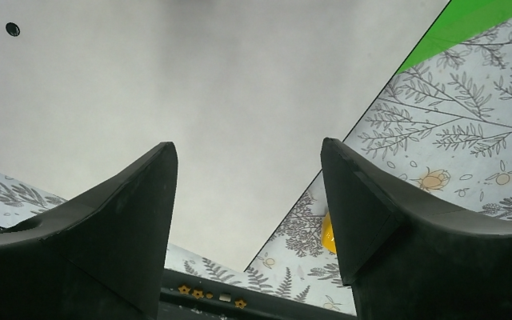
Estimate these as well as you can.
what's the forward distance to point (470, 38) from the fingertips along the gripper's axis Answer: Approximately 0.098 meters
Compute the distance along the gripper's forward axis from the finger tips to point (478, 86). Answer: Approximately 0.081 meters
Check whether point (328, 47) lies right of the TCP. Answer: Yes
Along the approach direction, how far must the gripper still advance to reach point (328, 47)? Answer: Approximately 0.091 meters
